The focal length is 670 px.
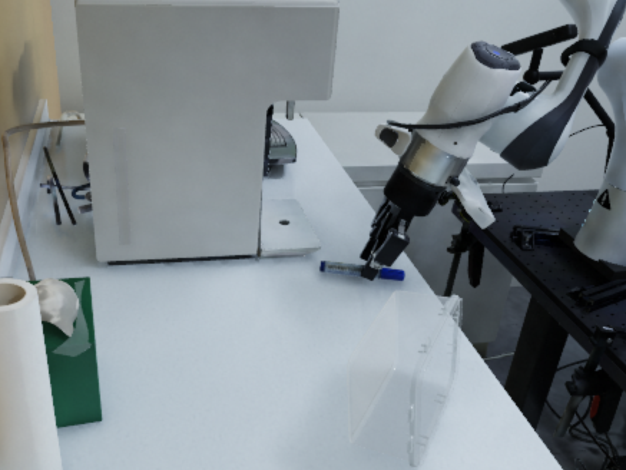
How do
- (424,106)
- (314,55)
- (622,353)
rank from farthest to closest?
(424,106) > (622,353) > (314,55)

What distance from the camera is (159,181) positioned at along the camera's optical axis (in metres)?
0.925

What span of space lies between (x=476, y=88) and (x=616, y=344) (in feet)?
1.795

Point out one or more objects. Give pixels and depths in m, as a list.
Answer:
- clear plastic container [417, 347]: 0.675 m
- light grey slab [265, 254]: 1.034 m
- thin grey-brown rod [32, 277]: 0.867 m
- light grey plate [281, 209]: 1.150 m

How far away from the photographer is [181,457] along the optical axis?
0.673 metres

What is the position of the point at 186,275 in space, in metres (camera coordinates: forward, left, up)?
(0.979, 0.187, -0.060)

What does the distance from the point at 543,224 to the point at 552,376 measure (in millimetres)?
329

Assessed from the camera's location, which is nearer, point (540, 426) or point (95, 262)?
point (95, 262)

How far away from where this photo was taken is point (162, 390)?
2.487ft

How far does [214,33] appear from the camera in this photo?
85.0 cm

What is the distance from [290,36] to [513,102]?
1.021ft

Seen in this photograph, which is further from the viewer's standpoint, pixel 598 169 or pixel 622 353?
pixel 598 169

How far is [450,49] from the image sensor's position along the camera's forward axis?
2.164 m

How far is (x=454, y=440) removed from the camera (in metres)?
0.737

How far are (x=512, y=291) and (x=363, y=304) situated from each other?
1.870 m

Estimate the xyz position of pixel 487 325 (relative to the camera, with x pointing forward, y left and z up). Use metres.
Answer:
(2.163, -0.554, -0.290)

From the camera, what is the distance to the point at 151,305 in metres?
0.903

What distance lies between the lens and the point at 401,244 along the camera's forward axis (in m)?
0.925
